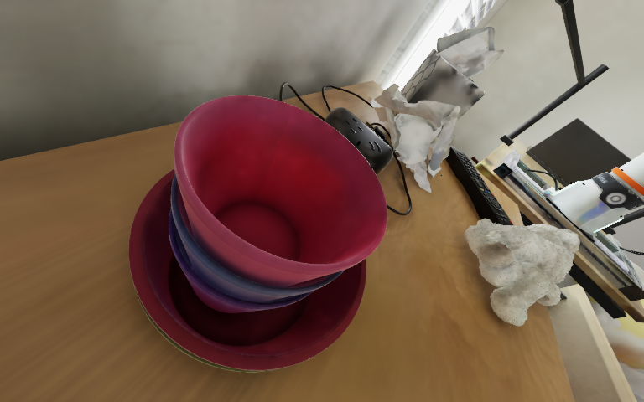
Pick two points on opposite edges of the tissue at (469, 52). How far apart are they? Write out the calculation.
Actual span ≈ 8.2 cm
Edges: (463, 31), (476, 74)
Span in pixels = √((476 - 463)² + (74 - 31)²) = 45 px
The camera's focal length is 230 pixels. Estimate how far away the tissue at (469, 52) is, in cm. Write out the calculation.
Distance from the camera = focal length × actual span / span in pixels = 230 × 8.2 / 45 = 41.9 cm
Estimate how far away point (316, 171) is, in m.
0.119
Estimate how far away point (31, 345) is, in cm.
9.9
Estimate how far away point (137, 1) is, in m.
0.163
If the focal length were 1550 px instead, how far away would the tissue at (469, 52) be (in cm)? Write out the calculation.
Distance from the camera = focal length × actual span / span in pixels = 1550 × 8.2 / 45 = 282.4 cm
